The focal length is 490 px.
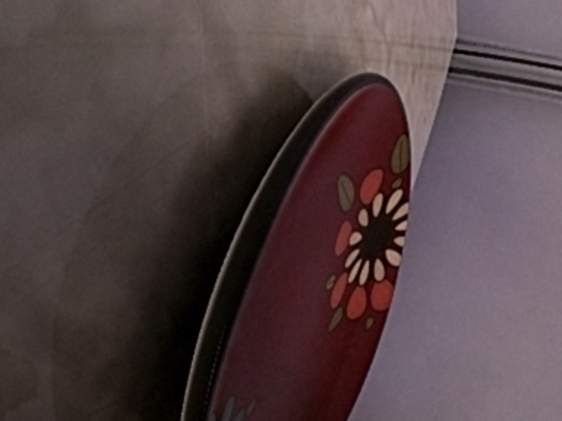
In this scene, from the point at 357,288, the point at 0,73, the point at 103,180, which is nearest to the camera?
the point at 0,73

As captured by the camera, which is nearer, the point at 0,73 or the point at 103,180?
the point at 0,73

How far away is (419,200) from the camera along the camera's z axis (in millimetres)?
414

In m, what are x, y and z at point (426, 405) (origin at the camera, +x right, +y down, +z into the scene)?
(0.104, 0.134, 0.315)

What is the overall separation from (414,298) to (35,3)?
35.0 centimetres

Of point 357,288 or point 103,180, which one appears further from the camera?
point 357,288

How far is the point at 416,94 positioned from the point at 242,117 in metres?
0.200

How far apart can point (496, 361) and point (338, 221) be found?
0.225 metres

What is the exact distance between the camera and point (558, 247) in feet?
1.169

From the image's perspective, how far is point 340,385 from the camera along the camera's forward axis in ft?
0.682

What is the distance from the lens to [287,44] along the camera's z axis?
0.405 ft

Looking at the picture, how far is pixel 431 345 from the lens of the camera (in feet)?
1.115

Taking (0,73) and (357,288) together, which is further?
(357,288)

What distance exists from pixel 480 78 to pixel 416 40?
9.59 inches

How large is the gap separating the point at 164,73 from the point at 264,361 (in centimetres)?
9.2

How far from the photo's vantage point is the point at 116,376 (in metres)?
0.090

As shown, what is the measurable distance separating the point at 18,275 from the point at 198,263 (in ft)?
0.158

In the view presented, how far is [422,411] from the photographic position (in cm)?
31.4

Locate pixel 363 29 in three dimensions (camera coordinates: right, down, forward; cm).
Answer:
(3.2, -6.7, 17.5)

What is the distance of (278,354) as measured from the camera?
0.152 meters

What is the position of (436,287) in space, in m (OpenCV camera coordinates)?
(0.121, 0.059, 0.365)

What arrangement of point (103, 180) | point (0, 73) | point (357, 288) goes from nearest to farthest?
point (0, 73)
point (103, 180)
point (357, 288)

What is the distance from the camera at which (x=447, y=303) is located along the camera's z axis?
1.167ft
